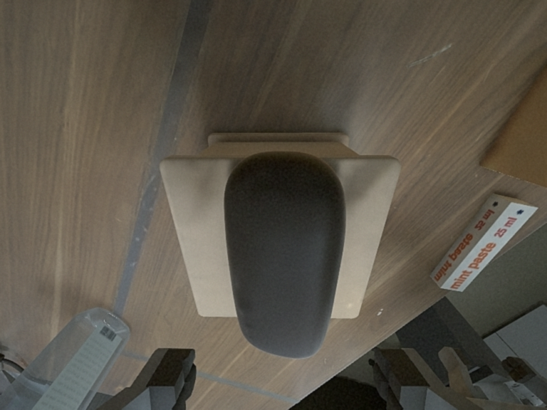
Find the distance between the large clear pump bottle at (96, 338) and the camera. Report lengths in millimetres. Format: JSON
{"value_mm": 323}
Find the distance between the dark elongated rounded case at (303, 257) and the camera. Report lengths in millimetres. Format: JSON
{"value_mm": 105}
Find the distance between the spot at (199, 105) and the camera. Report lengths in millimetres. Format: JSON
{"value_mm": 210}
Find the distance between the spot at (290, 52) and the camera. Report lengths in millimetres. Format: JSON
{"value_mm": 189}
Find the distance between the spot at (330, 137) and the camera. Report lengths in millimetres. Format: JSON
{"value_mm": 213}
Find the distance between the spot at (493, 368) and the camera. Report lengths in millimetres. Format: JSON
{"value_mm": 428}
